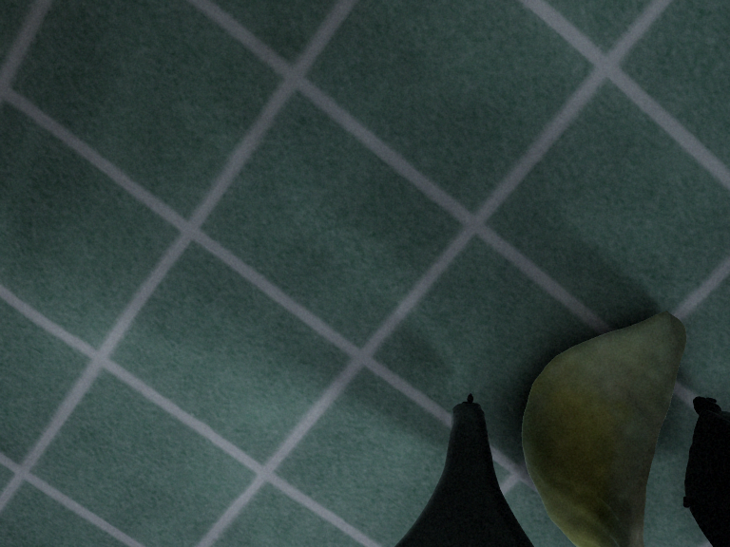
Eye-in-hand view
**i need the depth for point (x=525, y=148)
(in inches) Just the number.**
4.2

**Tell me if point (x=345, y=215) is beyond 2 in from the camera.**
Yes

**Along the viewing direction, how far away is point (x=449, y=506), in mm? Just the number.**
75

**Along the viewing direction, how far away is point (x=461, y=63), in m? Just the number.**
0.105

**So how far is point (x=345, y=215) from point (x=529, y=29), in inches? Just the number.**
2.0

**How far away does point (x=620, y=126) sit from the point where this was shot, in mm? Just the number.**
107

